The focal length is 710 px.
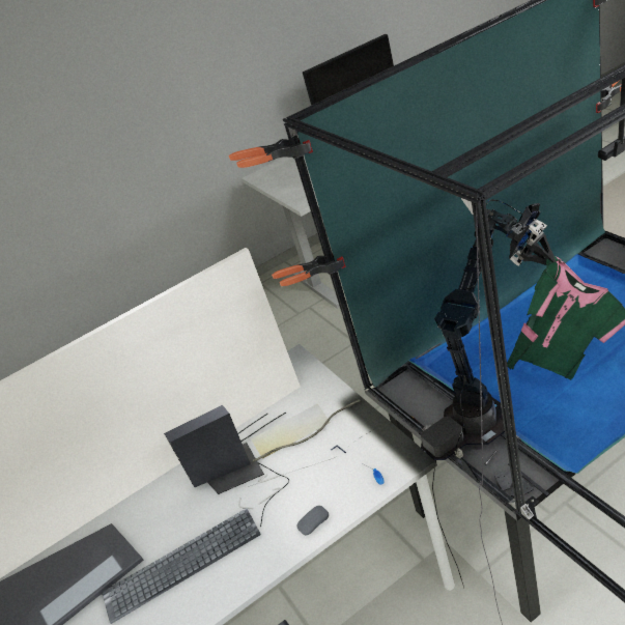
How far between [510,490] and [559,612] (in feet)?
2.434

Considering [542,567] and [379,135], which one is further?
[542,567]

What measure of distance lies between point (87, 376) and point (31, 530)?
0.552m

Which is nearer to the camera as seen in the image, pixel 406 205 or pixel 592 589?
pixel 406 205

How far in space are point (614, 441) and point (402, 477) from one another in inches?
25.08

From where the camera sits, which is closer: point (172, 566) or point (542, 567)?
point (172, 566)

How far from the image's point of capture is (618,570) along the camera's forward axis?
2.481 meters

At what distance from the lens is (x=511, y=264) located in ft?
8.589

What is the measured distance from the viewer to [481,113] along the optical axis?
224.2 centimetres

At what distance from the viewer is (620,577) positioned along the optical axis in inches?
96.80

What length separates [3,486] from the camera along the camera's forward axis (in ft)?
7.099

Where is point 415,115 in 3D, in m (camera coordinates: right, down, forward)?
(0.309, -0.591, 2.111)

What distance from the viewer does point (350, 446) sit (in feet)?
7.633

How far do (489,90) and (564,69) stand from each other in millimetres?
336

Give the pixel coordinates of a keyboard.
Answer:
[121,602]

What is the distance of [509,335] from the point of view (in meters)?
2.519

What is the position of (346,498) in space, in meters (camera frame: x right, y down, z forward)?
(0.106, 0.571, 2.163)

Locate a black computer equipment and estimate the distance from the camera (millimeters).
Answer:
[212,442], 2226 millimeters

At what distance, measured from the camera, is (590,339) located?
2.091 meters

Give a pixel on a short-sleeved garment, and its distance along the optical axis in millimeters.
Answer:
(568, 315), 2042 millimeters
